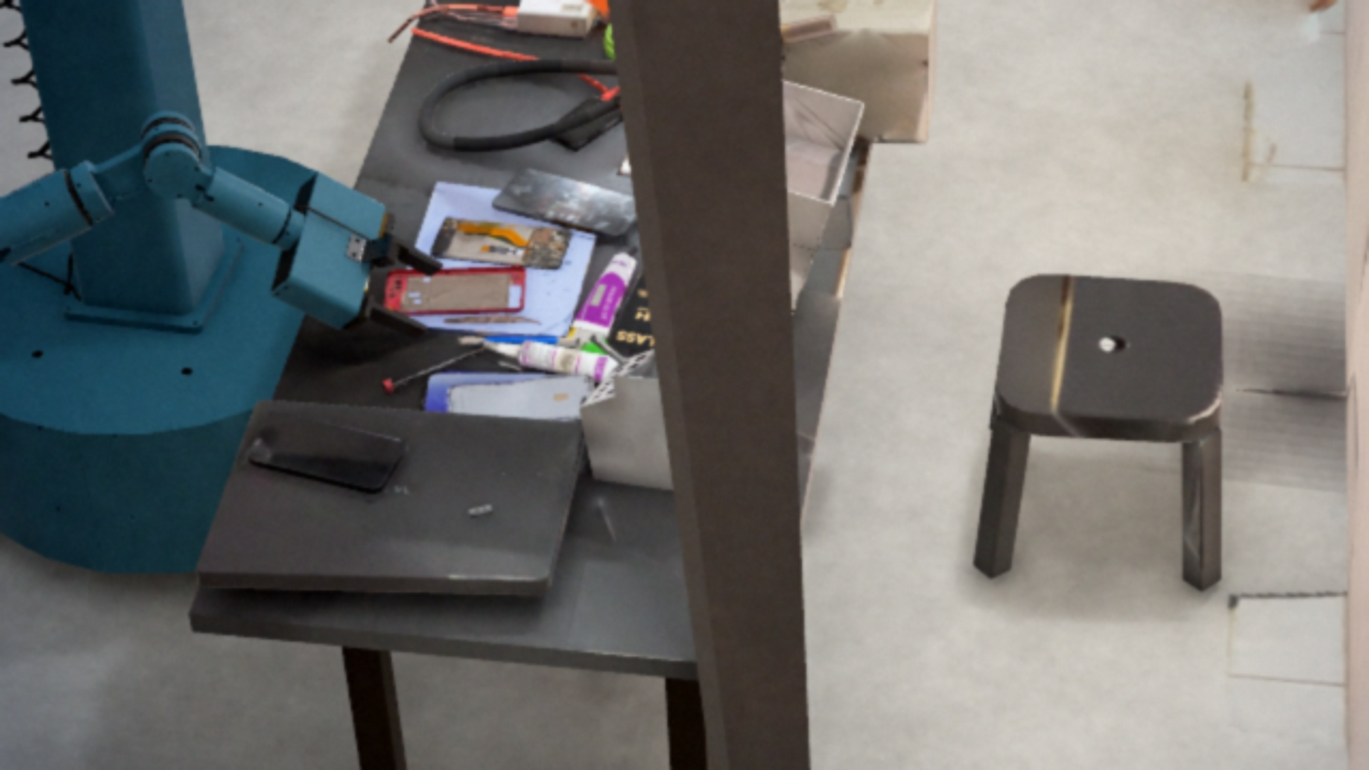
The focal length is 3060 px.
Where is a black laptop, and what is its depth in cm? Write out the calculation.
Position in the image: (274, 507)
Opposite edges: (222, 492), (566, 516)
Apparent size = sqrt((566 - 222)^2 + (516 - 492)^2) = 345 px
Actual size ≈ 34.4 cm
Distance = focal length * actual size / apparent size = 3060 * 34.4 / 345 = 305.1 cm
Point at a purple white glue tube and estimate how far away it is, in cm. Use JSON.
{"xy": [600, 311], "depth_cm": 327.6}
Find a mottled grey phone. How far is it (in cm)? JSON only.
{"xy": [527, 197], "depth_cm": 342.1}
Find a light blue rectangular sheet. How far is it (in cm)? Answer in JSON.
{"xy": [550, 309], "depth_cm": 328.5}
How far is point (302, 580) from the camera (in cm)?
293.6
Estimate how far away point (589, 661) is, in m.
2.917
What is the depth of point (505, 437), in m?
3.069
